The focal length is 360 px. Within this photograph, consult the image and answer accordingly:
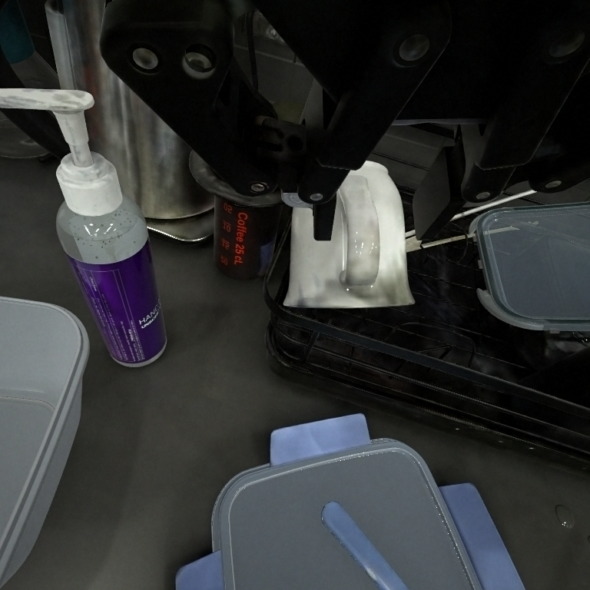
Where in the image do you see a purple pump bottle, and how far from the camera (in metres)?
[96,200], 0.183 metres

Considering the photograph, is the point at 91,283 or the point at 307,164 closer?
the point at 307,164

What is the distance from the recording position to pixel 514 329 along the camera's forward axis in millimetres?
339

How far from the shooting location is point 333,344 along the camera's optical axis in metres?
0.340

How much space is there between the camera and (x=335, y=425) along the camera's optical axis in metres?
0.280

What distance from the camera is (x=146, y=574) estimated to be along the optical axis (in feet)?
0.747

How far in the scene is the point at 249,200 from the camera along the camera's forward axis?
0.280 meters

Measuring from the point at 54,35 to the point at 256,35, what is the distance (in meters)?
0.191

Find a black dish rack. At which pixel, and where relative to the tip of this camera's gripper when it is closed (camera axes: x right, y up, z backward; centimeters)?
(275,306), offset (-4.6, -4.0, -5.7)

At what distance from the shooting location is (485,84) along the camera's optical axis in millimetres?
76

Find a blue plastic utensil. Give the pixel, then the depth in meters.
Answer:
(376,570), 0.235 meters

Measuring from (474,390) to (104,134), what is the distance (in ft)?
1.333

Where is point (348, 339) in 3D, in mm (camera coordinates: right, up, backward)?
(32, -27, -221)

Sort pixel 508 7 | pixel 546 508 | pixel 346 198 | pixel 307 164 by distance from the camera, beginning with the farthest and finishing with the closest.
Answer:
pixel 546 508 → pixel 346 198 → pixel 307 164 → pixel 508 7

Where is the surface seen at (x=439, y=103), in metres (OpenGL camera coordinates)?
(0.032, 0.043, -0.081)

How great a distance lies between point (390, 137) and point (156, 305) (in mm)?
345

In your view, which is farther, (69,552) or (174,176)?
(174,176)

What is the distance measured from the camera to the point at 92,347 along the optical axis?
1.017ft

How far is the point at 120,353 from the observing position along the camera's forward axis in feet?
0.929

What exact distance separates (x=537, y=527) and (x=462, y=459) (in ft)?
0.227
